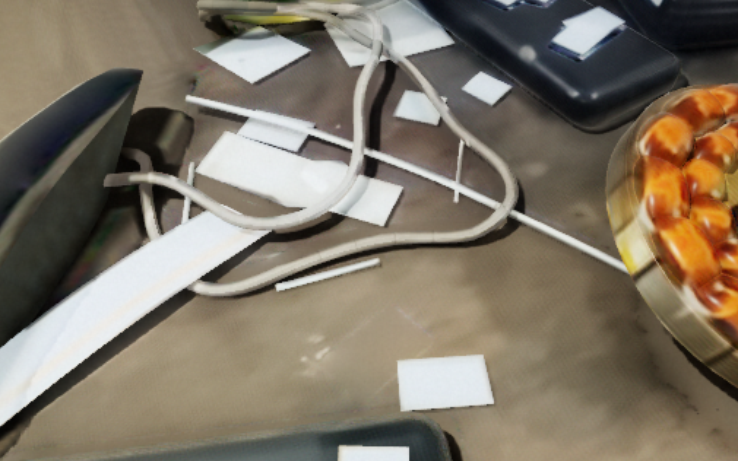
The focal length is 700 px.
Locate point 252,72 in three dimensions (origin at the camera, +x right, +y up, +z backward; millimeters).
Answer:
(-58, 78, -346)

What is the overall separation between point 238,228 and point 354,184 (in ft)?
0.172

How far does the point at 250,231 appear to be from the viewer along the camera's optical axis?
0.900 feet

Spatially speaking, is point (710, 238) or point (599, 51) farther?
point (599, 51)

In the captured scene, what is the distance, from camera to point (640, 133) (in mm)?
246

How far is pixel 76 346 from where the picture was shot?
0.235 metres

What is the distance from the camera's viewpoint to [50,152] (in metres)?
0.240

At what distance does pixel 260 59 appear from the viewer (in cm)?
35.3

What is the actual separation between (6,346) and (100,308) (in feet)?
0.102

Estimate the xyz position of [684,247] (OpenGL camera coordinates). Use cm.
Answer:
(9.7, -0.5, -21.5)

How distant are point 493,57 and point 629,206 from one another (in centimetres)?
14.1

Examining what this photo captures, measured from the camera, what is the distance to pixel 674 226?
21.9cm

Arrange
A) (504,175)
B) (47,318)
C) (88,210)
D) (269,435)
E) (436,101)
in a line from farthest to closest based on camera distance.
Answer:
(436,101) > (504,175) > (88,210) > (47,318) > (269,435)

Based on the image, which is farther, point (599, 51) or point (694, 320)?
point (599, 51)

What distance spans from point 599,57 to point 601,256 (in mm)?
111

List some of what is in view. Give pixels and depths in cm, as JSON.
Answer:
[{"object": "grey looped cord", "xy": [266, 279], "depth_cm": 25.7}, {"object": "white rectangular slip", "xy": [415, 374], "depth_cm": 23.5}, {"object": "long white strip", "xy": [59, 353], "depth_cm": 23.3}, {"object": "black plastic case", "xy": [624, 66], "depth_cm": 32.5}]

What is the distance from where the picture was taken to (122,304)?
24.6 cm

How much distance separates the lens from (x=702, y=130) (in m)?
0.251
